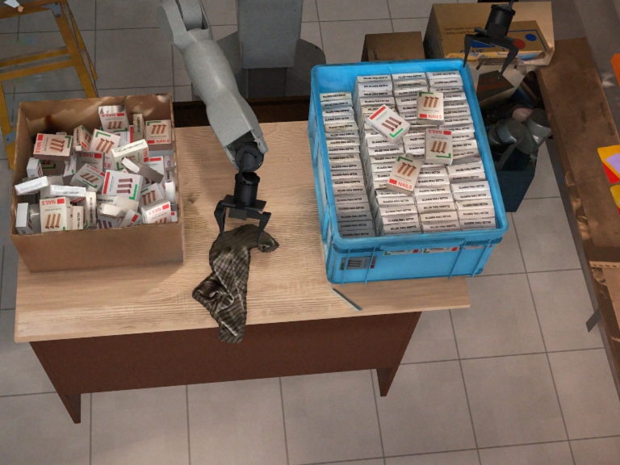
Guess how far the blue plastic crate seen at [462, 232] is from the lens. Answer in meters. 2.11 m
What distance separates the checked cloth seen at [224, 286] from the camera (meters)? 2.27 m
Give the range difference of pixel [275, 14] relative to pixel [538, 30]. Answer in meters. -0.55 m
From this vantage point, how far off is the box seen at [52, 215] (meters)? 2.12 m
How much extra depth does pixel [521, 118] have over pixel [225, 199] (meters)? 1.04 m
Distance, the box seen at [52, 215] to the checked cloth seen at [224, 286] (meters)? 0.46 m
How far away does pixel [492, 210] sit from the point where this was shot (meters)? 2.19 m
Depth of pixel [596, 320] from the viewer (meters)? 3.05 m
